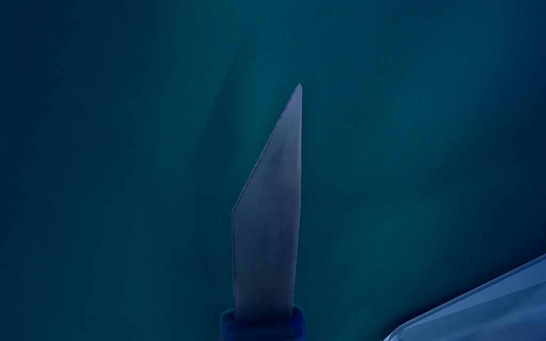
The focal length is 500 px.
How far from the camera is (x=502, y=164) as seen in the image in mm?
128

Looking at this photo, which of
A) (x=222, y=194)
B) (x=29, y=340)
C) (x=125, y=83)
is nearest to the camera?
(x=125, y=83)

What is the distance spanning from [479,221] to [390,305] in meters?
0.039

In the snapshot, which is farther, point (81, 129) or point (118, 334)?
point (118, 334)

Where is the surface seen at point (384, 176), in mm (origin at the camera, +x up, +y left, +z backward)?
(-2, -27, -124)

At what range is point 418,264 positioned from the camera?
0.147 m

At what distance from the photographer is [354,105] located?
0.110 m

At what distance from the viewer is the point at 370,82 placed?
0.107 m

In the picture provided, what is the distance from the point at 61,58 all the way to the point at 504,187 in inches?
4.38

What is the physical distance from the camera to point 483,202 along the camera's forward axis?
0.136 meters

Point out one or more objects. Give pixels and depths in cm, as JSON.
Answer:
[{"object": "blue handled knife", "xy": [274, 232], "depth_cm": 8.0}]

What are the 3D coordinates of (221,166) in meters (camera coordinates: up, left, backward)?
(0.001, 0.012, -0.114)

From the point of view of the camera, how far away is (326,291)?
148 millimetres

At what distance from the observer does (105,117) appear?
0.102m

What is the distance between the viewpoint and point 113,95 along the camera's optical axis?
0.326ft

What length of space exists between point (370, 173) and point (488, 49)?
0.125 ft

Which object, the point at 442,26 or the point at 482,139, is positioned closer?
the point at 442,26
